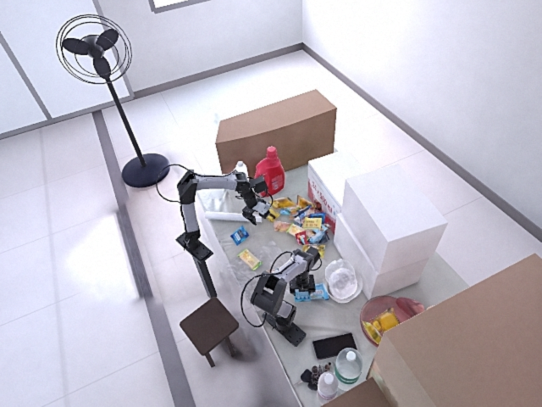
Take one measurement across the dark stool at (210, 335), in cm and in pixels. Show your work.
True size ≈ 22.9 cm
Opposite edges: (195, 347), (234, 318)
Size in the image = √((234 − 195)² + (347 − 318)²) = 49 px
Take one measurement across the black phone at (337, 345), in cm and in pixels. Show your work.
True size ≈ 16.8 cm
Opposite edges: (315, 351), (354, 341)
Size in the image = √((354 − 315)² + (351 − 341)²) = 40 px
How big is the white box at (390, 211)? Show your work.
True size ≈ 41.0 cm
Opposite edges: (367, 172), (420, 260)
Size in the image = √((420 − 367)² + (260 − 172)²) = 103 px
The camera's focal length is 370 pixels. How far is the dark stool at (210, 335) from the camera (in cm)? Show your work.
Depth = focal length × true size ÷ size in the image = 370 × 22.9 ÷ 49 = 172.9 cm
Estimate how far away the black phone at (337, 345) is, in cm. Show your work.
Depth = focal length × true size ÷ size in the image = 370 × 16.8 ÷ 40 = 155.4 cm
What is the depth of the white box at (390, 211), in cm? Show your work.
Depth = focal length × true size ÷ size in the image = 370 × 41.0 ÷ 103 = 147.3 cm
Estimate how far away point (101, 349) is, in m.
2.103
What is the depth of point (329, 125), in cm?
211.7
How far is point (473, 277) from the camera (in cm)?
225.2
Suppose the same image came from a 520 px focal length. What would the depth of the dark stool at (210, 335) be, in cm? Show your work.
Depth = focal length × true size ÷ size in the image = 520 × 22.9 ÷ 49 = 243.0 cm
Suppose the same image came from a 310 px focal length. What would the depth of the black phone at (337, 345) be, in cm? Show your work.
Depth = focal length × true size ÷ size in the image = 310 × 16.8 ÷ 40 = 130.2 cm
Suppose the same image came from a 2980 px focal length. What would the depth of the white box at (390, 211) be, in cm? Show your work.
Depth = focal length × true size ÷ size in the image = 2980 × 41.0 ÷ 103 = 1186.2 cm
